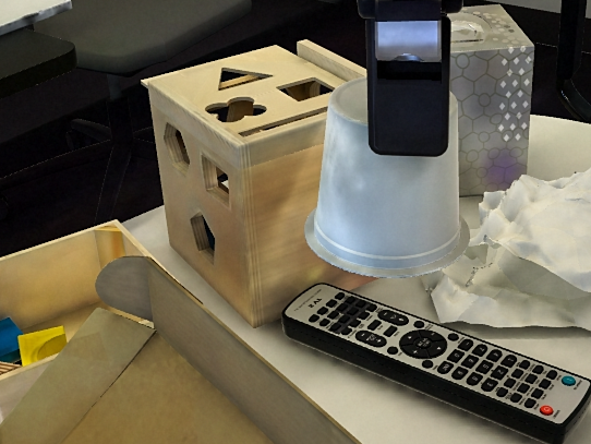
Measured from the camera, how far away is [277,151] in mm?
633

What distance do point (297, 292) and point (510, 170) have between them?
240 mm

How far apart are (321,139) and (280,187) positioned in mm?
42

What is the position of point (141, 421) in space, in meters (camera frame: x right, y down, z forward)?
(-0.075, 0.097, 0.475)

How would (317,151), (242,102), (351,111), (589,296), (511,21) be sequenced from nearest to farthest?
(351,111), (317,151), (589,296), (242,102), (511,21)

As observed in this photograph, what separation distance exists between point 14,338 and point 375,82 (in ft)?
1.527

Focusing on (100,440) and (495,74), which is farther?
(495,74)

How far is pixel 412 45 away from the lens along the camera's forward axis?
239 mm

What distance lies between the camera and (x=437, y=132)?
0.257m

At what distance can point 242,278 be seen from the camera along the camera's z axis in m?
0.675

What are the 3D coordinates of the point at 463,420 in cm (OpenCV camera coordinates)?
(10.2, 12.0, 59.6)

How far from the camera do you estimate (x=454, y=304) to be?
680mm

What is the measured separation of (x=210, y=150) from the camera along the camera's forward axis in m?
0.653

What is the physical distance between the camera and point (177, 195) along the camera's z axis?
738mm

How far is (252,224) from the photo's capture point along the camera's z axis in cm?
64.7

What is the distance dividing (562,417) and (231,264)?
0.805 ft

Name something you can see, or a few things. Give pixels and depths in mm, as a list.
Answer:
- black silver remote control (406,348): 621 mm

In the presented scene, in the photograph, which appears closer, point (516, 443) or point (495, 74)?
point (516, 443)
